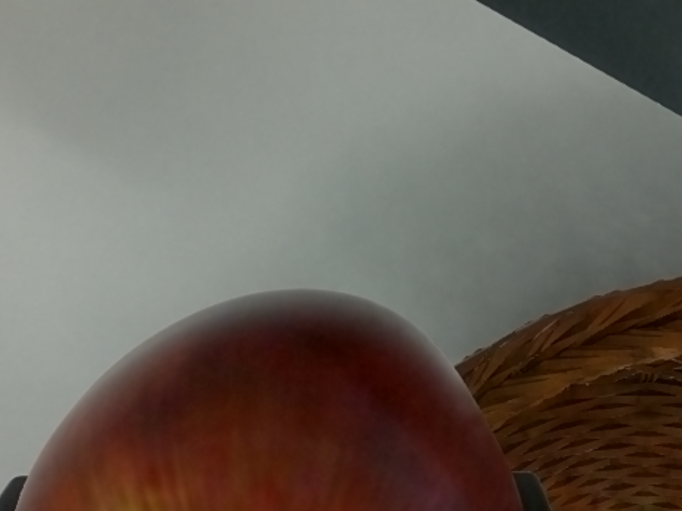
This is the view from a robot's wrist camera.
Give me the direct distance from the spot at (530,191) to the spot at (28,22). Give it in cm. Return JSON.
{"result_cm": 14.2}

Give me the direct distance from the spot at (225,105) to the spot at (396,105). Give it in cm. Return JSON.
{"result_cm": 4.6}

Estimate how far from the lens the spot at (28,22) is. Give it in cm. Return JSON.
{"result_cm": 28.4}

